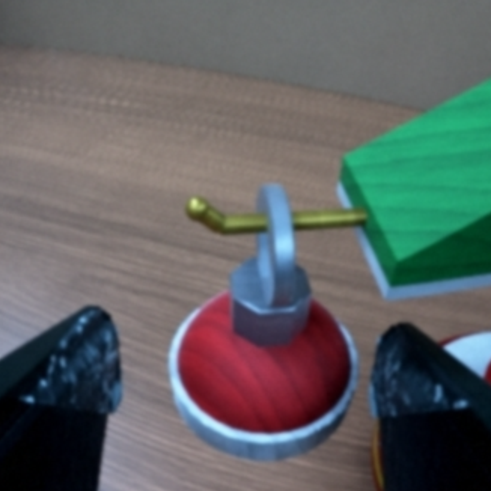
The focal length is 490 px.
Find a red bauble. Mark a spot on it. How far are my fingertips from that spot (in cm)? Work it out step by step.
Where the fingertips would meet: pixel (247, 341), depth: about 9.6 cm
Red bauble: pixel (276, 401), depth: about 7.7 cm
Ahead = object depth - fingertip depth = 7.7 - 9.6 = -1.9 cm
Right of the fingertips: about 0.6 cm
Down from the fingertips: about 0.5 cm
Distance = sqrt(ahead^2 + right^2 + down^2) = sqrt((-1.9)^2 + 0.6^2 + 0.5^2) = 2.1 cm
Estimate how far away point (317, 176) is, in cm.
34.1
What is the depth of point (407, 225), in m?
0.067
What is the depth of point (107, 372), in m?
0.082
